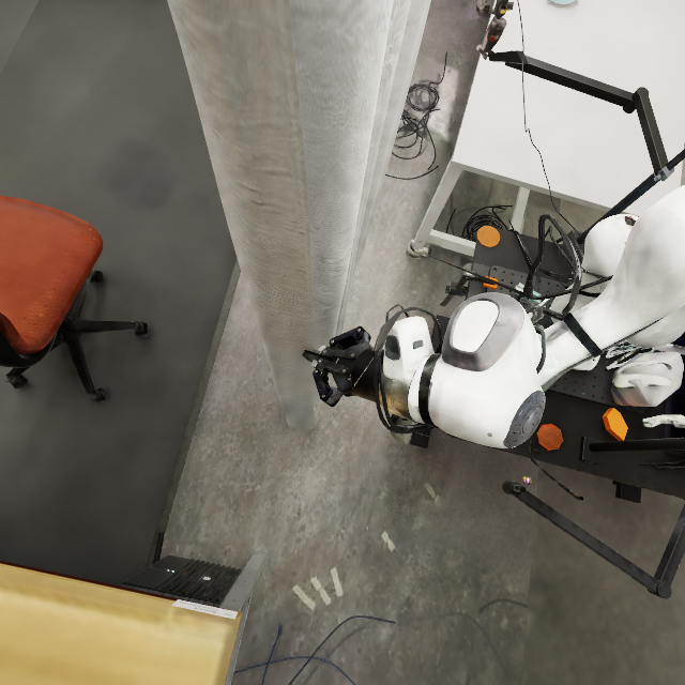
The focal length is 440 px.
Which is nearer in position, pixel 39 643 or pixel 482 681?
pixel 39 643

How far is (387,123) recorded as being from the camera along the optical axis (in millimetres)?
959

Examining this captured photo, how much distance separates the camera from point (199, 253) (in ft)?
6.871

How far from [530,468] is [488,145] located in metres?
1.337

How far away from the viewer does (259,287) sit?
0.506 metres

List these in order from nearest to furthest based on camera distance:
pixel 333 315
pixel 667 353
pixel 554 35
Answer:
pixel 333 315
pixel 667 353
pixel 554 35

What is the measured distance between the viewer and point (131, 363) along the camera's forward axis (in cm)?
193.7

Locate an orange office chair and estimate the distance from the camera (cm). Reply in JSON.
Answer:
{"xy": [29, 299], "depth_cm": 141.8}

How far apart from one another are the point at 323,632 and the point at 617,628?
1186mm

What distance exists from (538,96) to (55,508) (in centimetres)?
240.6

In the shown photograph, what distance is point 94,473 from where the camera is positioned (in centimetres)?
180.9

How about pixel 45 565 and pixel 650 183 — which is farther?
pixel 45 565

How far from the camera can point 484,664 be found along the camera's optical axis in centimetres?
171.3

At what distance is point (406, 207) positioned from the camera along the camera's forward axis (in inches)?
87.76

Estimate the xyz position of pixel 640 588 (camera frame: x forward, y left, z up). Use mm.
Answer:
(1821, -1237, -1019)

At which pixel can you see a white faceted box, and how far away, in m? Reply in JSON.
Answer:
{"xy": [651, 369], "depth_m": 1.055}

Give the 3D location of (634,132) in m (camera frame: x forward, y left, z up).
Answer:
(1.519, -1.010, 0.728)

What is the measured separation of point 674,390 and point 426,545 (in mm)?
1135

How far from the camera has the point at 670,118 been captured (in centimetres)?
154.5

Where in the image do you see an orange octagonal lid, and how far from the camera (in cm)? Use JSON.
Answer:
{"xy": [546, 440], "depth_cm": 110.3}
